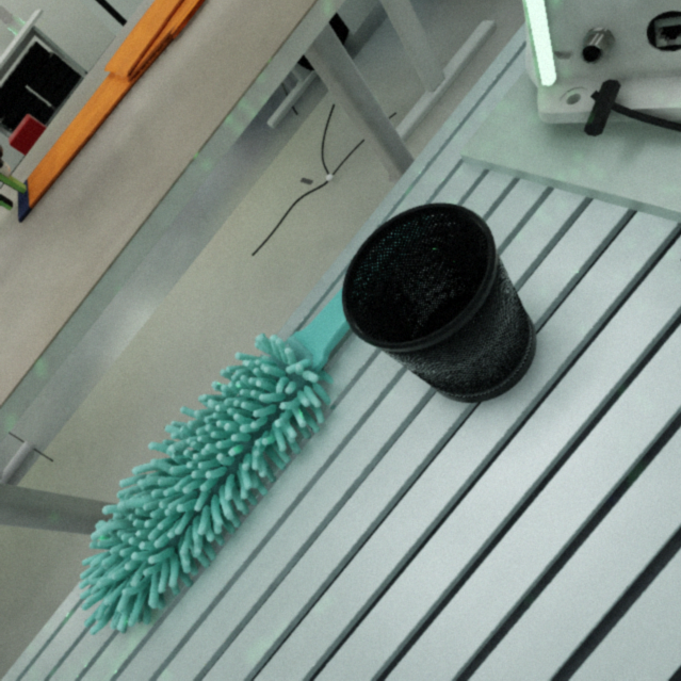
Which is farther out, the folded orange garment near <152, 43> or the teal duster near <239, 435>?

The folded orange garment.

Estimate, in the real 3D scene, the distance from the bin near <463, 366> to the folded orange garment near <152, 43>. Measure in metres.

0.569 m.

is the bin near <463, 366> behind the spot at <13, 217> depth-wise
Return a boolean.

False

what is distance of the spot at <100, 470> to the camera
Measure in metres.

1.806 m.

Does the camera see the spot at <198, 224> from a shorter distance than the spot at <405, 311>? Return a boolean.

False

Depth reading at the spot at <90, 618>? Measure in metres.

0.369 m.

